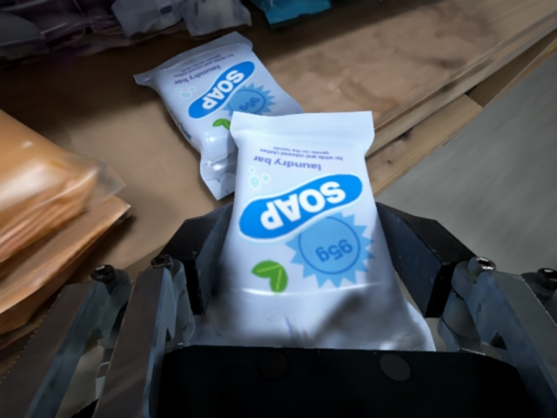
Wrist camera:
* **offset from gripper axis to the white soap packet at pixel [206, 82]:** 0.066 m to the left; 0.058 m up.
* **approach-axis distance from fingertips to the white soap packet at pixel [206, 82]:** 0.086 m.
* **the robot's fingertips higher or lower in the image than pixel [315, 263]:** Higher.
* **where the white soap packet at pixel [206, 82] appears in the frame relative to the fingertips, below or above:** Above.
